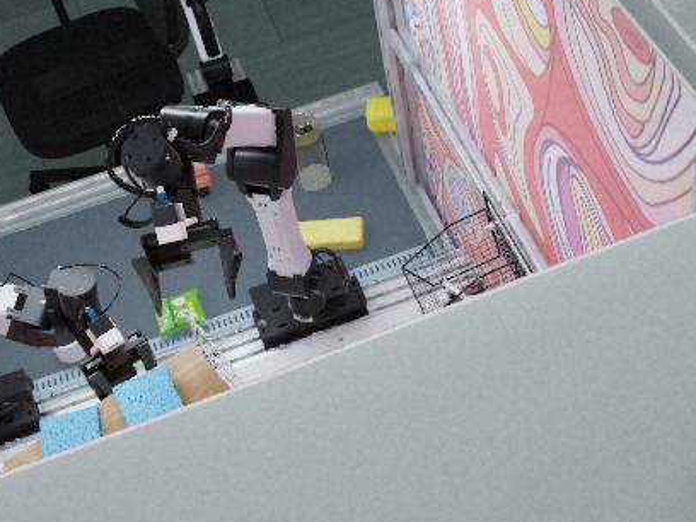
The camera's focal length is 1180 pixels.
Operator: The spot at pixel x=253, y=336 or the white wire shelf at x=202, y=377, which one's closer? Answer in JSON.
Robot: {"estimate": "white wire shelf at x=202, y=377"}
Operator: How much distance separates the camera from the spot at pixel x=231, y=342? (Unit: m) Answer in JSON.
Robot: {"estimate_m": 2.13}
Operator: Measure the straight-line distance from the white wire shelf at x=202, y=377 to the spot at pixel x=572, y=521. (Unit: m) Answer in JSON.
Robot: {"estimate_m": 0.54}
